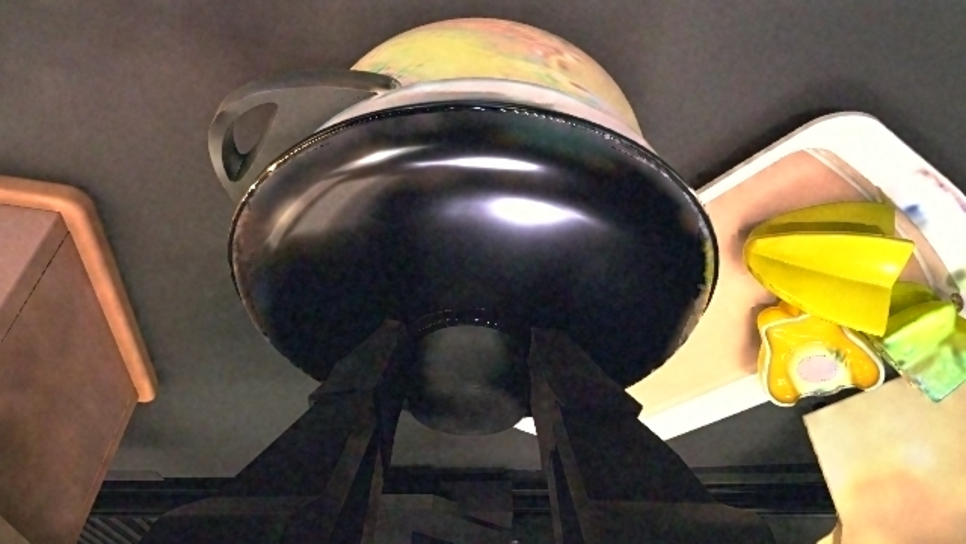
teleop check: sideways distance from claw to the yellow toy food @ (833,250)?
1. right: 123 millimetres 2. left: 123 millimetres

1. right: 123 millimetres

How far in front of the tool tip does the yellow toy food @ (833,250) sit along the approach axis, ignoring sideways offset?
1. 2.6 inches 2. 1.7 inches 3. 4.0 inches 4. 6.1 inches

1. 2.6 inches

